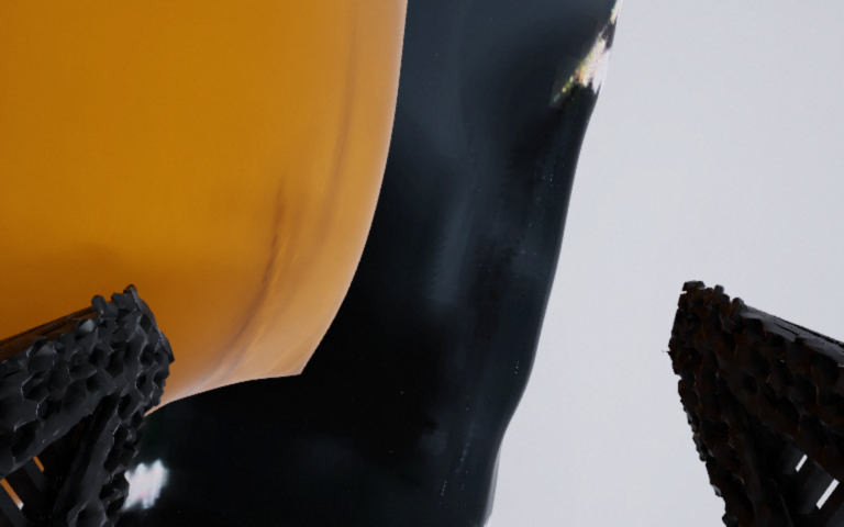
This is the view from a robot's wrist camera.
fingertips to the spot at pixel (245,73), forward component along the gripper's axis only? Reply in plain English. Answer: Still 3.0 in.
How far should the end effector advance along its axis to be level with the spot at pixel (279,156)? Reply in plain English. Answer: About 3.5 in along the axis.
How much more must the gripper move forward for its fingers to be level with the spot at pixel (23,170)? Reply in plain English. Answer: Estimated 0.8 in.
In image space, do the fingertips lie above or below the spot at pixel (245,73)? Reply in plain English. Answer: The fingertips appear below the spot at pixel (245,73) in the camera image.
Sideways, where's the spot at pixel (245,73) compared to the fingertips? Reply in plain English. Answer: Around 1.9 in to the left.
